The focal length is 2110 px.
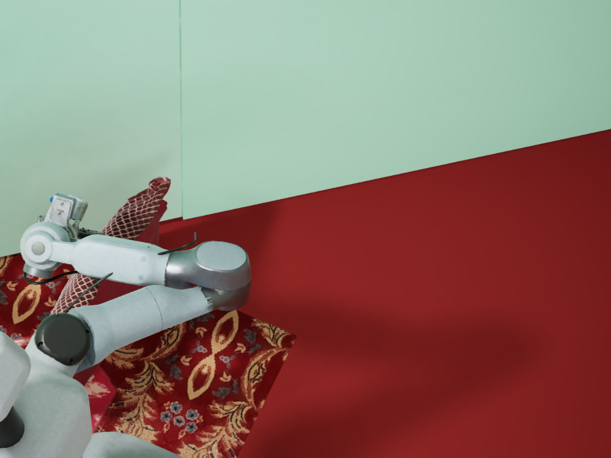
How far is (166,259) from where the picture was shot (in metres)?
3.986

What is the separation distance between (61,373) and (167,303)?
0.248 meters

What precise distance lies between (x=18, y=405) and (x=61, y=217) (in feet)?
1.631

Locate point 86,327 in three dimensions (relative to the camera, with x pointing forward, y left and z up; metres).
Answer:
(3.842, 0.398, -0.180)

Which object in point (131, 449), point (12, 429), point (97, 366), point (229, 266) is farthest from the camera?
point (97, 366)

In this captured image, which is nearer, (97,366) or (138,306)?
(138,306)

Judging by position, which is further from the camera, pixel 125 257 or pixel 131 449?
pixel 131 449

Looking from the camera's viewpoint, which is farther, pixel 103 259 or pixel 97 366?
pixel 97 366

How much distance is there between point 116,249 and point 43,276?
16.3 centimetres

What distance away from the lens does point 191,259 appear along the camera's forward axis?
395.7 centimetres

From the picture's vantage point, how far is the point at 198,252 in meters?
3.961

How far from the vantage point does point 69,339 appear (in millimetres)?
3816

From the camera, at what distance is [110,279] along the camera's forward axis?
13.098ft

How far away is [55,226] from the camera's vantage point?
4030 millimetres

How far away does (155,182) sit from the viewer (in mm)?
4435

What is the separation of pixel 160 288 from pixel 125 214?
1.683ft

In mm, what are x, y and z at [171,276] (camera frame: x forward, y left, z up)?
(3980, 252, -89)

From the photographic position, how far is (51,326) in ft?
12.518

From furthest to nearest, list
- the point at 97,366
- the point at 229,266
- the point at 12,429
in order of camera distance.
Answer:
1. the point at 97,366
2. the point at 229,266
3. the point at 12,429

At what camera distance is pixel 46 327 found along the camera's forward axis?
12.508ft

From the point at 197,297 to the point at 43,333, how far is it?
308 mm

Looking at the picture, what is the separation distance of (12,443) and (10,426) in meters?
0.051

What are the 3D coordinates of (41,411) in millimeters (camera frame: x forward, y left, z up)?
(3731, 466, -322)
